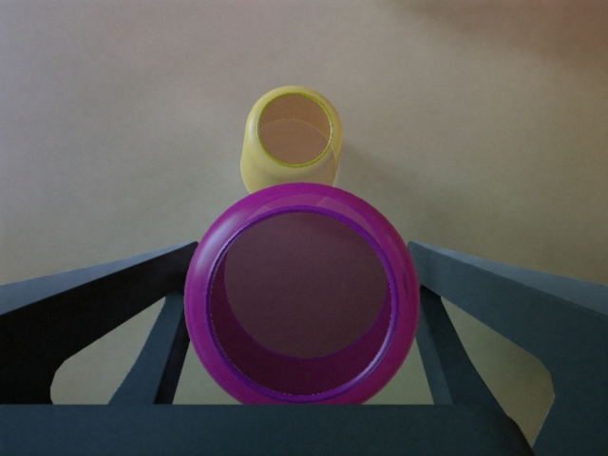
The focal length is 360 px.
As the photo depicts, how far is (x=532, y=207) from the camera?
29.9 centimetres

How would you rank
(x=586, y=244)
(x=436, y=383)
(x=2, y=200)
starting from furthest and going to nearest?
(x=586, y=244) → (x=2, y=200) → (x=436, y=383)

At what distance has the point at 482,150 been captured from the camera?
0.299 m

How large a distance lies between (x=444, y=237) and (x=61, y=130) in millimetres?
313

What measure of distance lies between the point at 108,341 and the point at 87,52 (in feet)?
0.734

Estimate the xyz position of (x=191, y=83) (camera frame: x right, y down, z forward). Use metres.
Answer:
(-0.090, -0.116, 0.284)

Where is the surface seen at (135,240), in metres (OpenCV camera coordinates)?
(-0.129, 0.010, 0.272)

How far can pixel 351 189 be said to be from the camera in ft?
0.944

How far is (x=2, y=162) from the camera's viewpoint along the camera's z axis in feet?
0.879

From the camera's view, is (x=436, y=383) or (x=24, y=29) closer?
(x=436, y=383)

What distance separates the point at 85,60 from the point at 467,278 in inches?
12.76

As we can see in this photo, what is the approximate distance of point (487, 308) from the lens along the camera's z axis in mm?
62

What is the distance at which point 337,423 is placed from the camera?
0.025 meters

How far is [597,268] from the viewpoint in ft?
0.982

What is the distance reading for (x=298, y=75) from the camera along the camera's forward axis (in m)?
0.291

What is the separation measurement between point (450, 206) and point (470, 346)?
0.114 metres

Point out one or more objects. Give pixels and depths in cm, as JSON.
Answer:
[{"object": "purple plastic cup", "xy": [344, 311], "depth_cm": 8.0}]

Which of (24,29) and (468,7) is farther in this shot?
(468,7)
